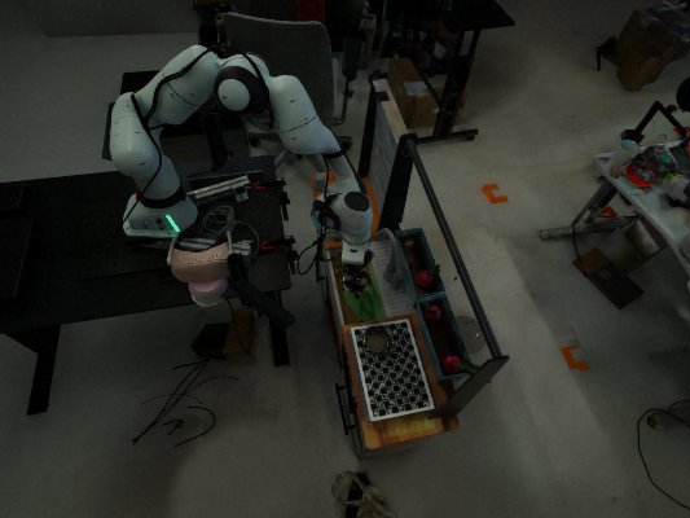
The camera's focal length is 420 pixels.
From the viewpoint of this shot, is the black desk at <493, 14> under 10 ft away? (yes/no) Yes
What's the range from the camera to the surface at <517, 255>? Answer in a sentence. The scene depth at the surface at <517, 255> is 7.6 ft.
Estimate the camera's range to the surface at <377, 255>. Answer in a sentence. The distance from the camera to the surface at <377, 255> is 5.2 ft.
